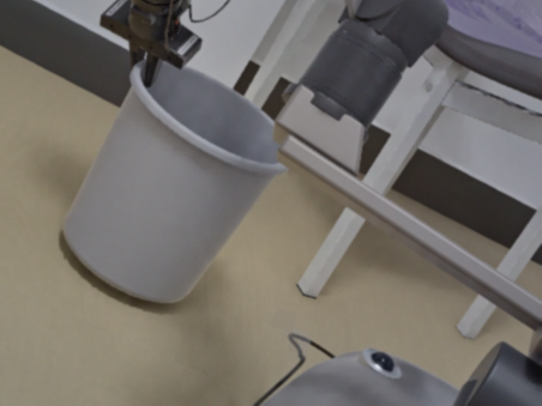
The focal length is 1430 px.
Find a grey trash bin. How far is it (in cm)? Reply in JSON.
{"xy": [158, 231], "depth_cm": 171.8}
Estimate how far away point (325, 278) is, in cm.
207.8
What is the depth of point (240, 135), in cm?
186.4
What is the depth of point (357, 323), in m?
2.097
